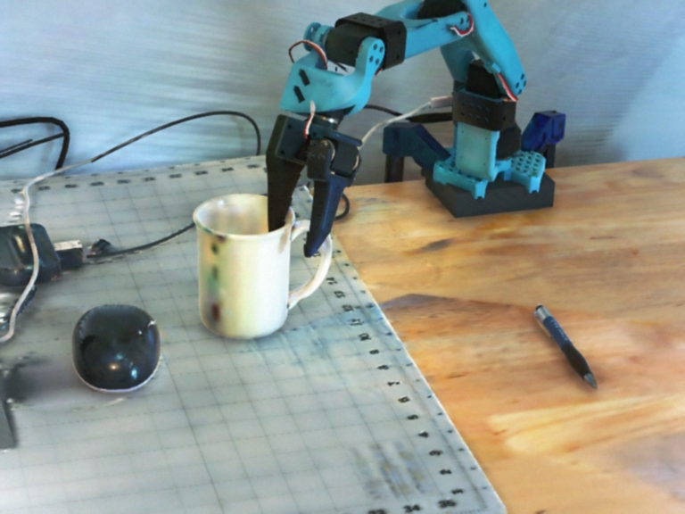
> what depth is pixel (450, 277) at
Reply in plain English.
The depth is 1.55 m.
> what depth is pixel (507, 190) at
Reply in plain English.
The depth is 1.66 m.
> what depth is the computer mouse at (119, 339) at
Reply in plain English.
The depth is 1.35 m.
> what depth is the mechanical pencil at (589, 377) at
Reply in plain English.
The depth is 1.38 m.
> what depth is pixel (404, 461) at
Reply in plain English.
The depth is 1.28 m.
